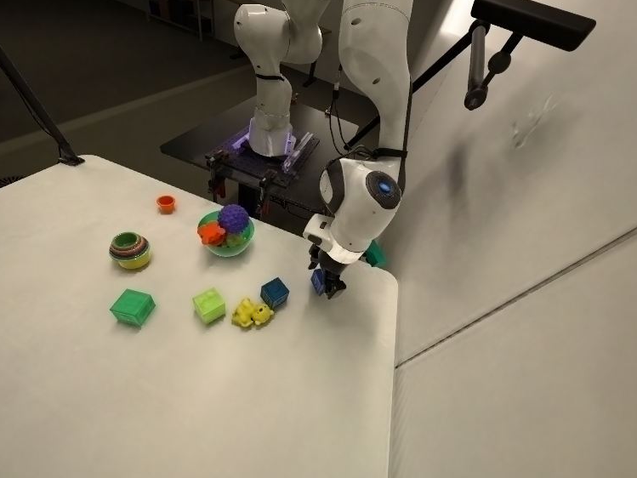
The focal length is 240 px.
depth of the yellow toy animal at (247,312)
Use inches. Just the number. 23.3
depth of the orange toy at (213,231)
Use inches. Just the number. 24.9
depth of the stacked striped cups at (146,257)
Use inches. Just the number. 24.8
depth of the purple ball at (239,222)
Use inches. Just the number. 25.0
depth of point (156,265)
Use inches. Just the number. 25.3
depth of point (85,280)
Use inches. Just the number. 22.6
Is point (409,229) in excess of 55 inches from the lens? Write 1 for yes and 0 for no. 0
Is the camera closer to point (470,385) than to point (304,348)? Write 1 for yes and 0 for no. 1
